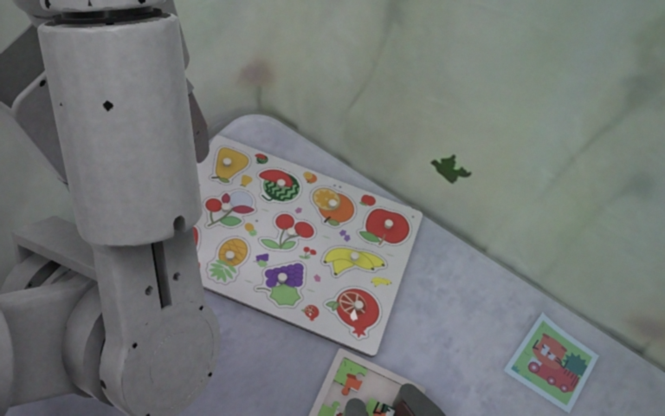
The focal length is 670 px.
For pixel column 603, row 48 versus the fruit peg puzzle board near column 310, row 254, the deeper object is the fruit peg puzzle board near column 310, row 254.
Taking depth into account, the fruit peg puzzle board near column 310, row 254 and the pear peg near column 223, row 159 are 17.4 centimetres apart.
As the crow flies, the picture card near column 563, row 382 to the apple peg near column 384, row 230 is 28.1 centimetres.
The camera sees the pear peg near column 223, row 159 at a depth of 88.0 centimetres.
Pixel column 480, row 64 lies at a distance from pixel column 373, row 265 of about 27.3 centimetres.
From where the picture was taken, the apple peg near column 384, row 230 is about 86.8 centimetres away.
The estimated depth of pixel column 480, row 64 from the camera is 73.0 centimetres.
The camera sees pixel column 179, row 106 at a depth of 36.8 centimetres.
